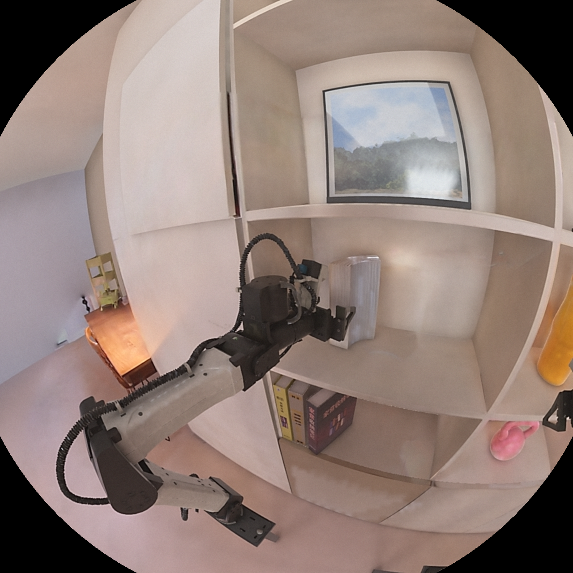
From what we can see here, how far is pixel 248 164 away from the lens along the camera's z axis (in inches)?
14.46

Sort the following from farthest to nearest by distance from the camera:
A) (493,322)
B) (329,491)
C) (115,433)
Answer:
(329,491) → (493,322) → (115,433)

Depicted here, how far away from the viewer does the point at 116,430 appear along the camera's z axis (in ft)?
0.44

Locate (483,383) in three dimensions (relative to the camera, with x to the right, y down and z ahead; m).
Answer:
(0.426, 0.210, 0.316)

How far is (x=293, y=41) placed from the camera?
295mm

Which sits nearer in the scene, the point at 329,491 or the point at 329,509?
the point at 329,491

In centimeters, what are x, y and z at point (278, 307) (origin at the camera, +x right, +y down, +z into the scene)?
(-1.2, 3.1, 33.0)

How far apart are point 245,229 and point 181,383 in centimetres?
28.6

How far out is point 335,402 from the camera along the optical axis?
1.654 ft

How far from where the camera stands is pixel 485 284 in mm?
405

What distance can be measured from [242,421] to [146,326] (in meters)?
0.61

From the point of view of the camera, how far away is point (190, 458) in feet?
3.65

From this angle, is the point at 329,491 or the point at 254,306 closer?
the point at 254,306

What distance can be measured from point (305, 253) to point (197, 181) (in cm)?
34.2

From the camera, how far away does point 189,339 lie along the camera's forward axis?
65.8 cm

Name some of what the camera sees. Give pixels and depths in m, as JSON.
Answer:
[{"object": "dark purple book", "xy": [321, 409], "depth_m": 0.466}]

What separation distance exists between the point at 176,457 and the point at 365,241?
5.664 feet

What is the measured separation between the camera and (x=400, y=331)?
56.9 cm
